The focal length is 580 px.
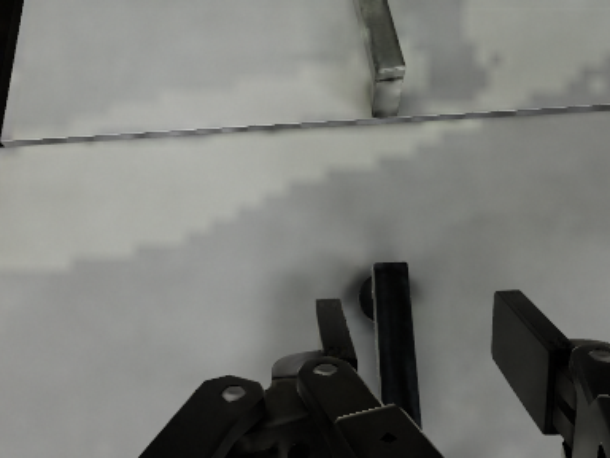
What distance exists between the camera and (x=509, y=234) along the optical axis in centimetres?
23.9

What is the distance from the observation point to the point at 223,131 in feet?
0.865

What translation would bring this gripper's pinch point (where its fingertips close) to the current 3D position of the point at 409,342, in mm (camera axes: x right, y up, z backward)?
(2, -10, -23)

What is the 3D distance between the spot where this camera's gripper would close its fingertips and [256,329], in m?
0.077

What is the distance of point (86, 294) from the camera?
0.231 meters

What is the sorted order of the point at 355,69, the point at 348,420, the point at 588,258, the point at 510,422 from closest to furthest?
1. the point at 348,420
2. the point at 510,422
3. the point at 588,258
4. the point at 355,69

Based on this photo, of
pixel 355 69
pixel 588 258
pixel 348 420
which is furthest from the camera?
pixel 355 69

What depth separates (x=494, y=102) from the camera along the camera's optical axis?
0.867 ft

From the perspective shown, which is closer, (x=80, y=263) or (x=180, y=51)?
(x=80, y=263)

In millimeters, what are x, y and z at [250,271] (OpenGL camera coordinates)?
(-22, -17, -234)

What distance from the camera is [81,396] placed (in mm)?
215

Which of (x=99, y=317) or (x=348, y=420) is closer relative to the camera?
(x=348, y=420)

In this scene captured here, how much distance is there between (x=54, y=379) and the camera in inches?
8.59

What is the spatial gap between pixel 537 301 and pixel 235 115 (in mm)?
150

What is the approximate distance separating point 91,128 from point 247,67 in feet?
0.251

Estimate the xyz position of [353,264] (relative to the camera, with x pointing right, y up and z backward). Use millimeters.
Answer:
(19, -14, -234)

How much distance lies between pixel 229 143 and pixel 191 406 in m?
0.165

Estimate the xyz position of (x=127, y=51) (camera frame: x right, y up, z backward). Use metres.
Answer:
(-0.085, 0.085, -0.279)

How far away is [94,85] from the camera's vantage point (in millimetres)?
272

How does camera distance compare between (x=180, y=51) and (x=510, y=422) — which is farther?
(x=180, y=51)

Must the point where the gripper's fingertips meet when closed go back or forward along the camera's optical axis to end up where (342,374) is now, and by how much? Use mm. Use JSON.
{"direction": "back", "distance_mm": 51}

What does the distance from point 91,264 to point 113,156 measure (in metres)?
0.050

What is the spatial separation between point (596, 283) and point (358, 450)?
6.97 inches

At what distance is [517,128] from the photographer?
25.8 centimetres

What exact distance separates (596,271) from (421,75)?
114 mm

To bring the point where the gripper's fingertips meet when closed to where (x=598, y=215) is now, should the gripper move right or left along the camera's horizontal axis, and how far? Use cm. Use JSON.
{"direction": "right", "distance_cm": 8.9}

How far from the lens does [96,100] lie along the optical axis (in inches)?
10.56
